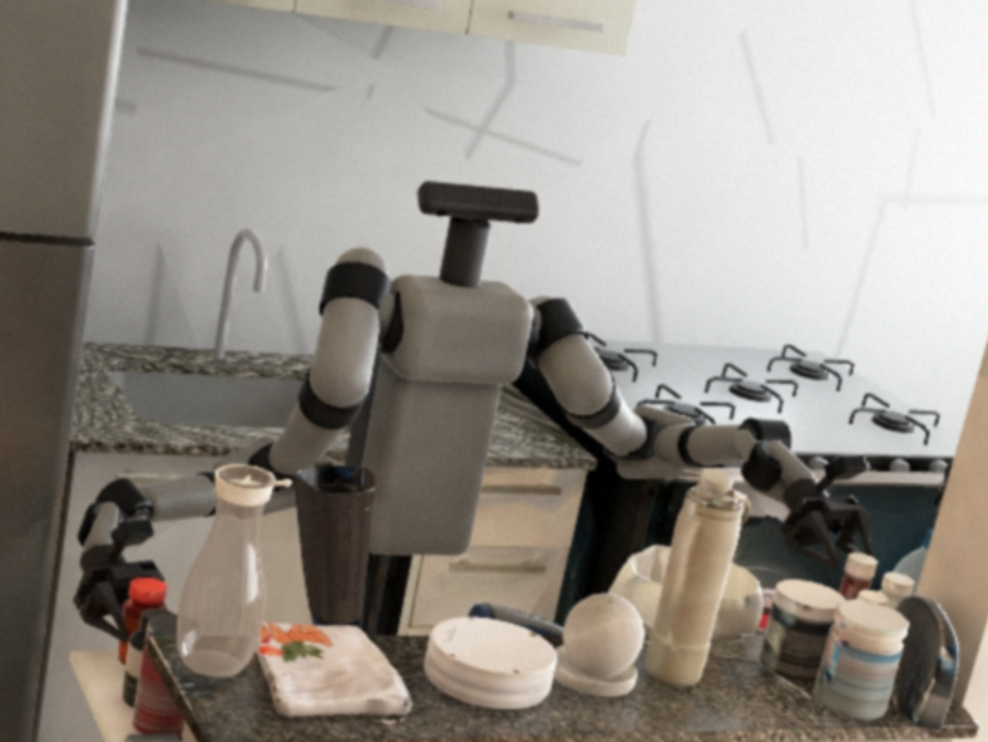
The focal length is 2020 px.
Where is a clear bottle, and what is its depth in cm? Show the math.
Pixel: (225, 605)
Edge pixels: (208, 675), (242, 506)
Apparent span = √((242 − 208)² + (675 − 506)²) = 172 px
Real span ≈ 20.7 cm
Distance from the camera = focal length × real span ÷ apparent span = 2020 × 20.7 ÷ 172 = 243.1 cm
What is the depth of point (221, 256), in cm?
387.5
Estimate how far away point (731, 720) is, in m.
2.476
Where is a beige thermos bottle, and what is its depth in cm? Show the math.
Pixel: (672, 625)
Edge pixels: (663, 581), (722, 595)
Apparent span = √((722 − 663)² + (595 − 581)²) = 61 px
Real span ≈ 7.5 cm
Distance from the camera = focal length × real span ÷ apparent span = 2020 × 7.5 ÷ 61 = 248.4 cm
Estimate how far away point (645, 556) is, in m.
2.833
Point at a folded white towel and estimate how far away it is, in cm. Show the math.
Pixel: (316, 658)
Edge pixels: (263, 668), (394, 668)
Apparent span = 394 − 263 = 131 px
Real span ≈ 15.6 cm
Distance from the camera = focal length × real span ÷ apparent span = 2020 × 15.6 ÷ 131 = 240.5 cm
